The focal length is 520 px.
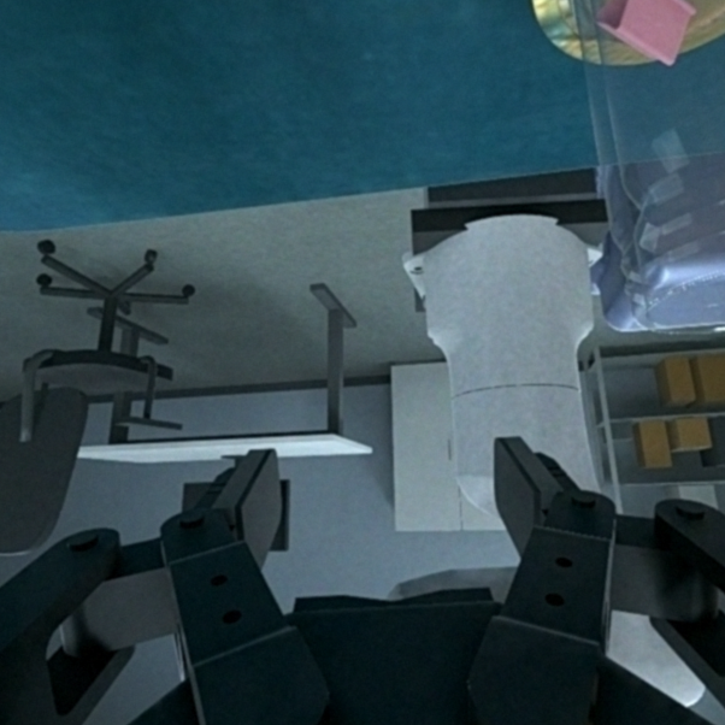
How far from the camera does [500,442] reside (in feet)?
0.461

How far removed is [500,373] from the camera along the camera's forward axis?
409 millimetres

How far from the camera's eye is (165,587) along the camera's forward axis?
10.2 cm

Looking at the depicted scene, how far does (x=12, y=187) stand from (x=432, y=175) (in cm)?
32.3

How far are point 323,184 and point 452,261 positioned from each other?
12.8cm

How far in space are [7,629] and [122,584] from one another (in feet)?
0.069

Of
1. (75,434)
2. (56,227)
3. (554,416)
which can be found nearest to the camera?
(554,416)

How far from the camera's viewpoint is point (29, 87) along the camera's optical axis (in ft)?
1.017

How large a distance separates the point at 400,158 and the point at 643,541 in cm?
33.0

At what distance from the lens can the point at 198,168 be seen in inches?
15.17

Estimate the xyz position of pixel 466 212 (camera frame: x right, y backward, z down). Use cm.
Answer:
(9.0, -43.8, -12.9)

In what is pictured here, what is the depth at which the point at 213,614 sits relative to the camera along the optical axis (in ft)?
0.236

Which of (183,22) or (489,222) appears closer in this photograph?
(183,22)

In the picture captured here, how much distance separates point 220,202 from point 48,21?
0.176 metres

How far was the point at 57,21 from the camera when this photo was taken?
0.872ft

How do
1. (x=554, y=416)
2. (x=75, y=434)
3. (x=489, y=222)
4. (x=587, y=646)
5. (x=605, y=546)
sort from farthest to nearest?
(x=75, y=434), (x=489, y=222), (x=554, y=416), (x=605, y=546), (x=587, y=646)

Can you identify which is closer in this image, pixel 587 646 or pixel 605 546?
pixel 587 646

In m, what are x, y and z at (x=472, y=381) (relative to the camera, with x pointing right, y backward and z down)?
(0.092, -0.424, 0.015)

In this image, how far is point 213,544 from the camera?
0.323 ft

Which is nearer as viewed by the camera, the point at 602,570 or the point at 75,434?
the point at 602,570

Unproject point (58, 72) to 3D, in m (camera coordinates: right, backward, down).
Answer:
(-0.172, -0.299, -0.165)

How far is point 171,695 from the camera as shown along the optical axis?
6.8 centimetres

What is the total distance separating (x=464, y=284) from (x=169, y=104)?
0.254 m
